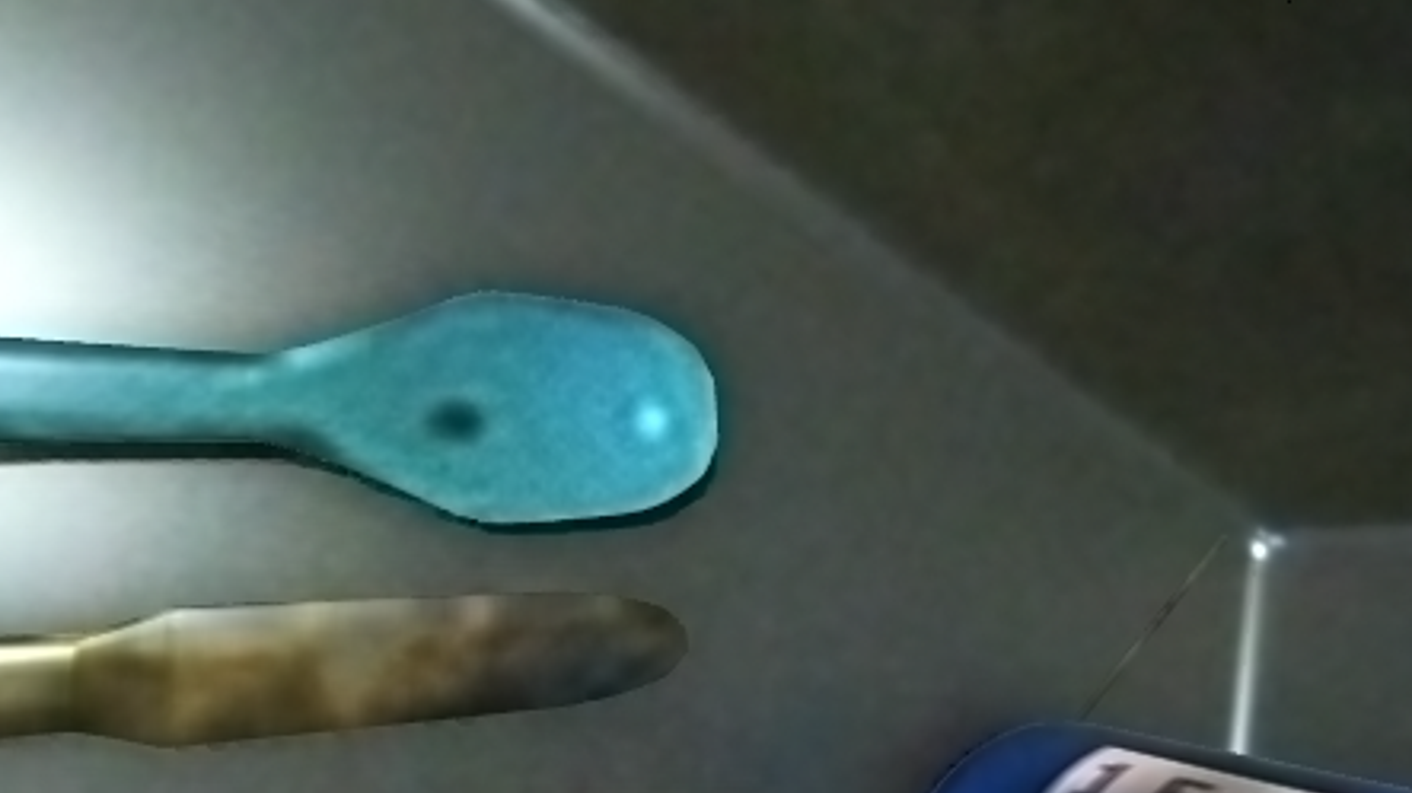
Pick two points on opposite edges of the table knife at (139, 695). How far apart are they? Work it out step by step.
Real size ≈ 1.6 cm
Opposite edges: (135, 618), (142, 744)
Size in pixels = √((142 − 135)² + (744 − 618)²) = 126 px
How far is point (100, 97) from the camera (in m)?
0.106
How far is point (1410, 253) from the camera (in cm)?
11.3
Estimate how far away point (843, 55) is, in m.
0.124
